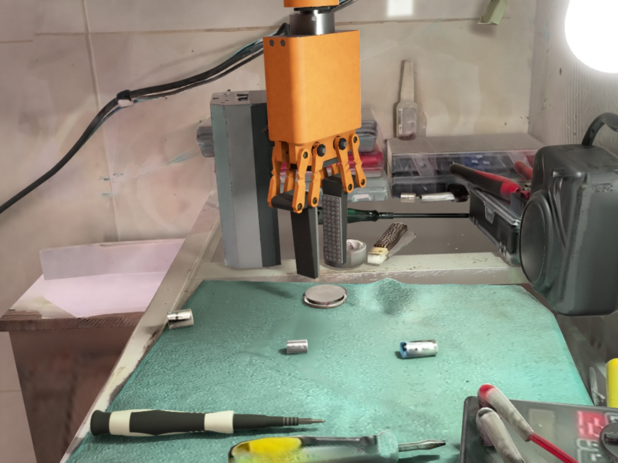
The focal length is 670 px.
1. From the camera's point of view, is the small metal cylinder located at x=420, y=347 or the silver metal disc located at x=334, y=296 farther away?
The silver metal disc is farther.
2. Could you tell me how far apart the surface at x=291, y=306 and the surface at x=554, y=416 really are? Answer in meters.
They're about 0.28 metres apart.
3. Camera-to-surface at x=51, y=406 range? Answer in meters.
It's roughly 0.96 metres from the lens.
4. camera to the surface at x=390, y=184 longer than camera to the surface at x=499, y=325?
Yep.
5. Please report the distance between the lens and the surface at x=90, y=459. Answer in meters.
Roughly 0.41 metres.
